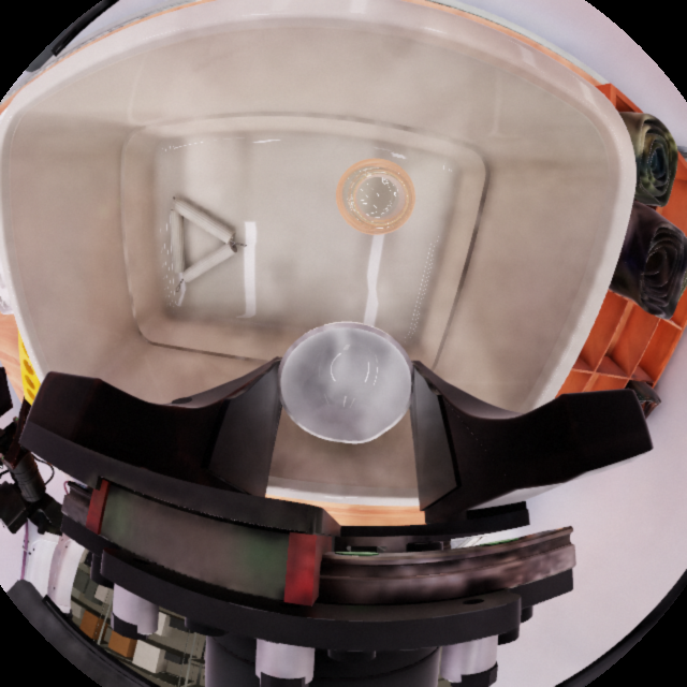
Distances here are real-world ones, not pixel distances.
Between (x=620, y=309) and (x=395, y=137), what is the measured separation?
25.4 cm

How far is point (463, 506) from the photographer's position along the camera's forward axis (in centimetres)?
6.7

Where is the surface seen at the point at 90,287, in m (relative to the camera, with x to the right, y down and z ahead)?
(-0.176, -0.039, 0.145)

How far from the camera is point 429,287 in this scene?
0.226m

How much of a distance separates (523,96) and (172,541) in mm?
140

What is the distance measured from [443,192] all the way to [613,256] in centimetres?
14.6

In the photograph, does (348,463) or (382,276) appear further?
(382,276)

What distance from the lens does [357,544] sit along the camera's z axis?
0.202 feet

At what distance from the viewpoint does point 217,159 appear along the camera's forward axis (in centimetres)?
17.7

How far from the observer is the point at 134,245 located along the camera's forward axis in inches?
7.03

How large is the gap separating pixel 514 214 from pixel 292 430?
0.593 feet

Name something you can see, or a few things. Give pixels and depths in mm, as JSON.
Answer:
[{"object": "bowl", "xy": [318, 382], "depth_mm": 153}, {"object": "grey clay triangle", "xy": [214, 258], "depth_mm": 208}]

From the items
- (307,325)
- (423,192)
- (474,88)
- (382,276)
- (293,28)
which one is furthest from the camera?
(307,325)

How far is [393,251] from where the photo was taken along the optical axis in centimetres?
21.5

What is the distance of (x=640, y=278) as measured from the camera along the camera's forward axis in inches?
4.65

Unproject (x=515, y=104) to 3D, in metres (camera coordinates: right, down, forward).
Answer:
(0.065, -0.090, 0.069)

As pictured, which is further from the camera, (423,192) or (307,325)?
(307,325)

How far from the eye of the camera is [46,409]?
0.106 ft
